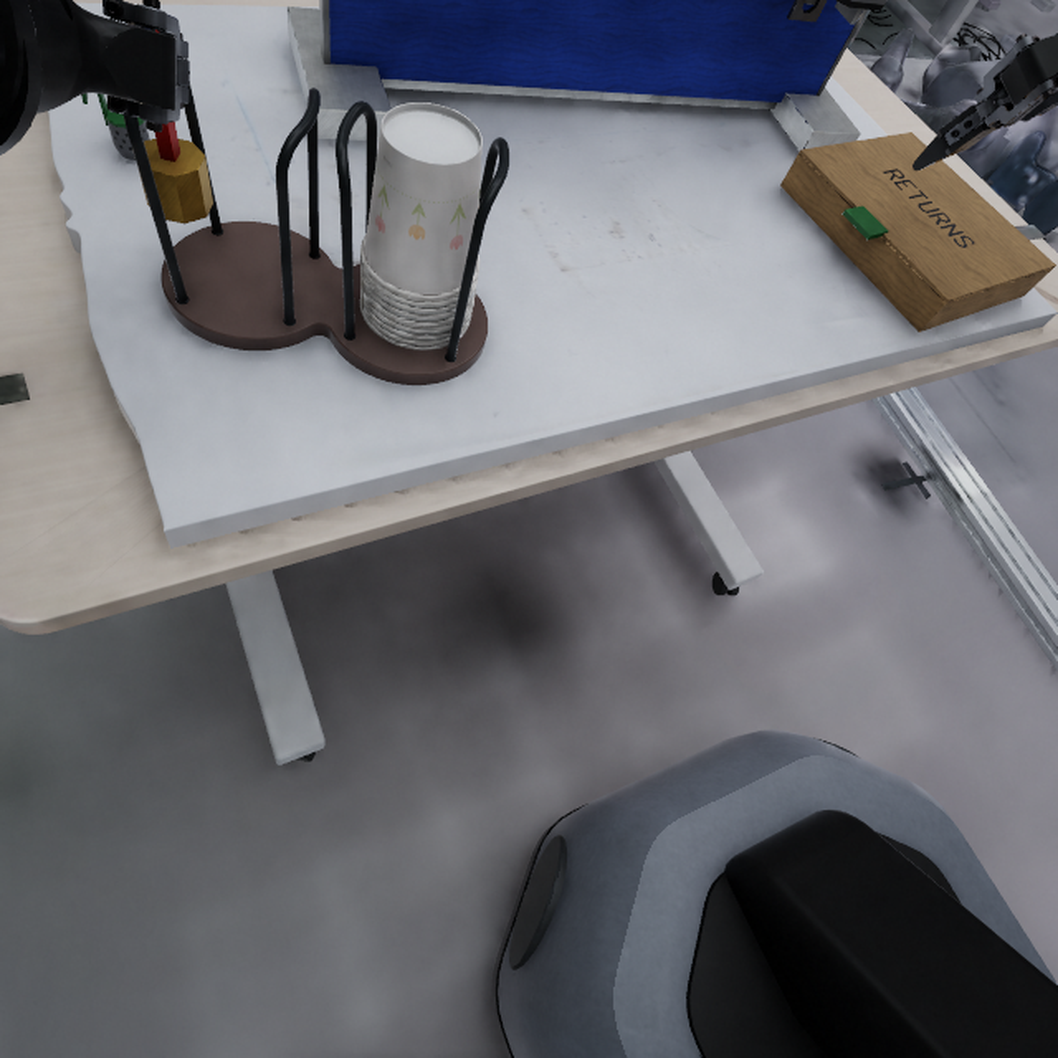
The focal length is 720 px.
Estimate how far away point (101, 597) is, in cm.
37.1
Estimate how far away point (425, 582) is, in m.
1.091
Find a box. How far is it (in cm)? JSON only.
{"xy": [974, 260], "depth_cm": 61.9}
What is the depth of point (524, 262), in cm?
54.4
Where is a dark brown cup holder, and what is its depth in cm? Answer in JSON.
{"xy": [238, 290], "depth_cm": 45.3}
